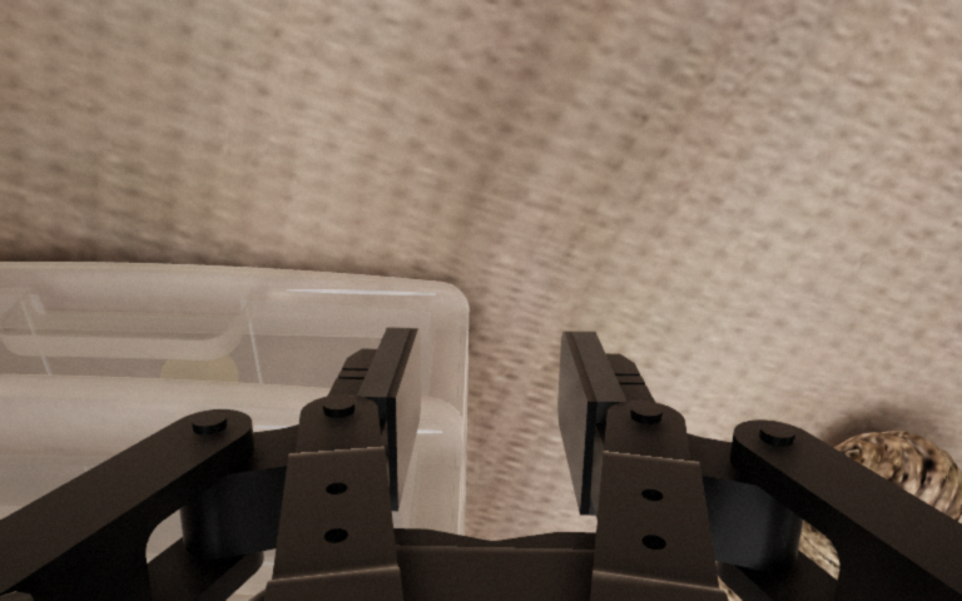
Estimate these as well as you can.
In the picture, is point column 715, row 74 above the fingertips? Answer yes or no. Yes.
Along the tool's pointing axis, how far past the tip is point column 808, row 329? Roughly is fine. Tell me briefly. Estimated 0.10 m.
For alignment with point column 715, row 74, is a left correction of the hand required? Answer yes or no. No.
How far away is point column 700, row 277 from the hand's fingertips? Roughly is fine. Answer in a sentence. I'd put it at 0.12 m.
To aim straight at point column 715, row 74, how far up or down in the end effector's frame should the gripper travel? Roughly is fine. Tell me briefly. Should be 0.06 m up.
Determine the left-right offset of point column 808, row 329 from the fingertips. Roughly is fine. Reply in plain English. 0.11 m to the right to line up with point column 808, row 329.
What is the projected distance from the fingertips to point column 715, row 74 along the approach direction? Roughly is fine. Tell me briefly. About 0.07 m, forward only.
